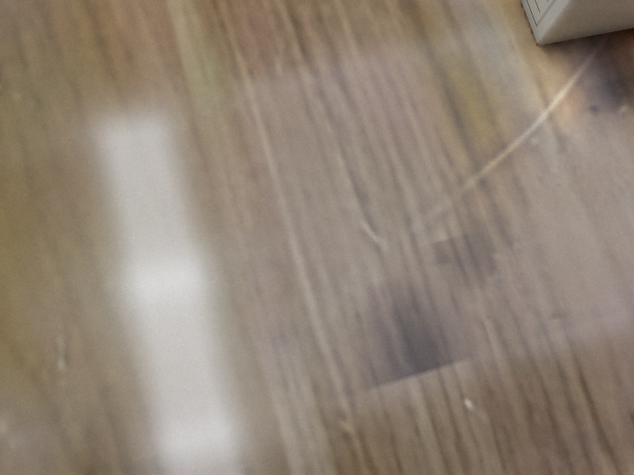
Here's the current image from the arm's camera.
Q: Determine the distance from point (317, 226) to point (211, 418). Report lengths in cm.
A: 5.6 cm.
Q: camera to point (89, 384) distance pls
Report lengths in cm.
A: 17.8 cm.
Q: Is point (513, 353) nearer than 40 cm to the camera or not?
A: Yes.
